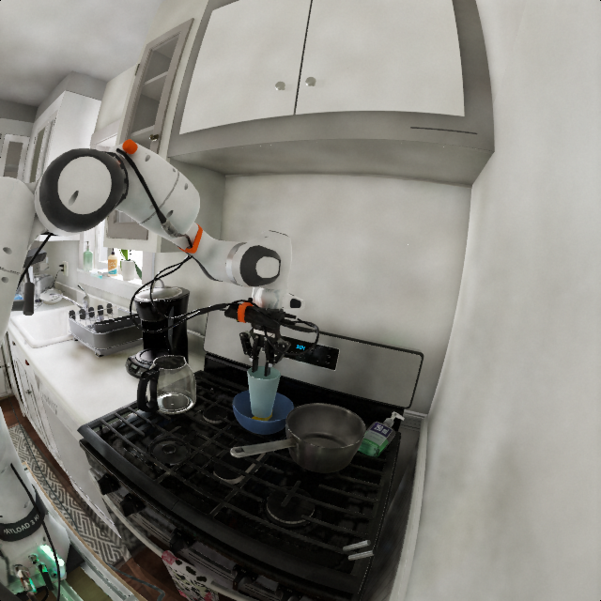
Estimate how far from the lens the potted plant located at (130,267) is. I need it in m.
1.402 m.
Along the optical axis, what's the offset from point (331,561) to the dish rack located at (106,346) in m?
0.641 m.
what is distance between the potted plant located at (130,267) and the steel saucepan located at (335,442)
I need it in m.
1.350 m.
